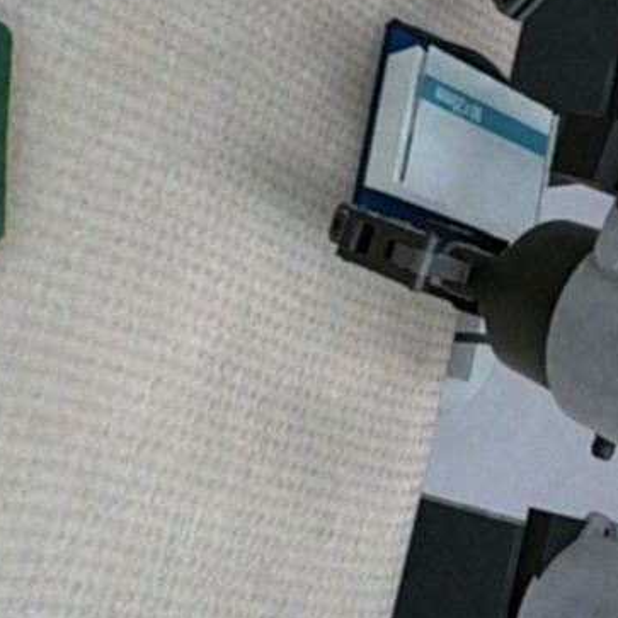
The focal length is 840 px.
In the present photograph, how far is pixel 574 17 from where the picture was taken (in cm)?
76.8

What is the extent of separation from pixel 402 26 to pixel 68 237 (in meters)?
0.26

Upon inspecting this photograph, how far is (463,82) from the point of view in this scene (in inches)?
21.42

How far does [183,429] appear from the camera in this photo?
49.7 centimetres

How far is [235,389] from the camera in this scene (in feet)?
1.69

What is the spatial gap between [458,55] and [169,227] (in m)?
0.25

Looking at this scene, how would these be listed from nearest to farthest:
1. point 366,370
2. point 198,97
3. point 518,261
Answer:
point 518,261 < point 198,97 < point 366,370

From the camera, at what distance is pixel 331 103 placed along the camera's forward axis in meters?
0.55

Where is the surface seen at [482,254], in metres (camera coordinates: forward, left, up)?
(0.373, -0.079, 0.025)

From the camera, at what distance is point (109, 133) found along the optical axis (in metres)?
0.47

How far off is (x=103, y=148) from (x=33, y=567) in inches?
8.62

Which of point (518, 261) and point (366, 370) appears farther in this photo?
point (366, 370)

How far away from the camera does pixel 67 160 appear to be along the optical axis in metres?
0.46

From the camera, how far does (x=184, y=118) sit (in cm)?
49.4

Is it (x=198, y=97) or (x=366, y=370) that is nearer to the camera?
(x=198, y=97)

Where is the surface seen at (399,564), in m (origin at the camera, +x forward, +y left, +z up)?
(0.586, -0.064, -0.175)

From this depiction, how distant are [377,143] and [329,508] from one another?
0.777 feet

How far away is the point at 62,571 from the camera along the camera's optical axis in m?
0.46

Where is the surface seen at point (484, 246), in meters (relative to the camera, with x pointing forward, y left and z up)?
(0.392, -0.084, 0.030)

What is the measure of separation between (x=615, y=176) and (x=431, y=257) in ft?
0.28

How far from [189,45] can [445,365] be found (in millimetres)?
280

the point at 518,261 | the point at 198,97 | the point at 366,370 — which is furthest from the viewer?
the point at 366,370
